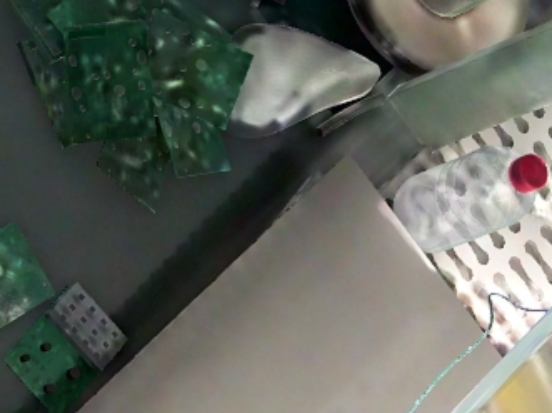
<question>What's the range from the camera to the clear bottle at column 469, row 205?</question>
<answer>280 centimeters</answer>
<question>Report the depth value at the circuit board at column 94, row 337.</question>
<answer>271 centimeters</answer>
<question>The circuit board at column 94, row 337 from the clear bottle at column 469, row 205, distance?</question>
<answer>29 centimeters</answer>
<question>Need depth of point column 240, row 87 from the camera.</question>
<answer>277 centimeters</answer>
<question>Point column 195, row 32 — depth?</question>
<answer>276 centimeters</answer>
